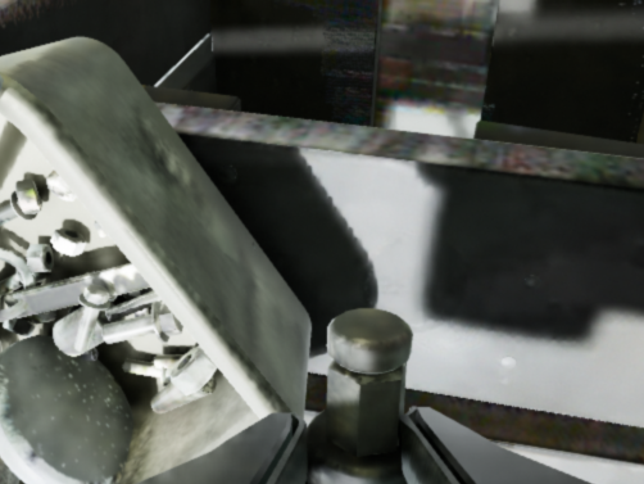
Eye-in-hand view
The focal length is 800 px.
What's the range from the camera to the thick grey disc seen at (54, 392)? approximately 23.7 centimeters
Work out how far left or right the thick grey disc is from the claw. left 8.8 centimeters
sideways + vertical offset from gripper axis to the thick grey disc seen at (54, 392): left 8.8 centimeters and down 3.8 centimeters
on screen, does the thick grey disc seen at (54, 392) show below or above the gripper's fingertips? above
